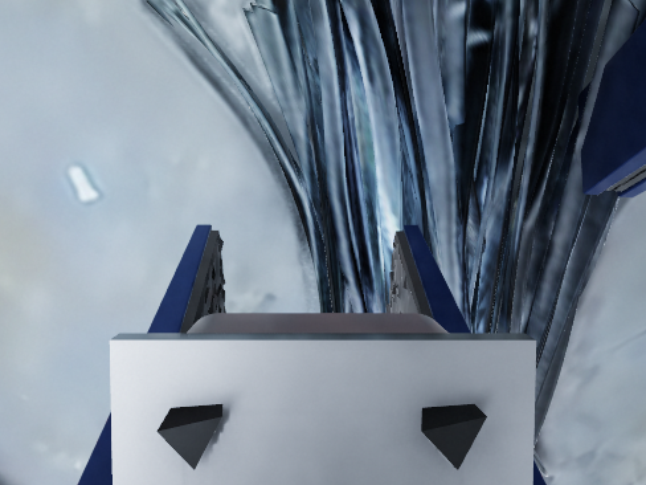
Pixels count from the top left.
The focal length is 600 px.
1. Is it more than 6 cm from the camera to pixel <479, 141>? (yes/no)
yes
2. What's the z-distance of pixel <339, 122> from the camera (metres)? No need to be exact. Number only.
0.14
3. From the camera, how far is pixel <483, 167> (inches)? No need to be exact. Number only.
6
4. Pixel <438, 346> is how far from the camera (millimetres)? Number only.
38
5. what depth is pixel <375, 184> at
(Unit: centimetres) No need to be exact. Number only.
16
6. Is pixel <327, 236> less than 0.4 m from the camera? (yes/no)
yes
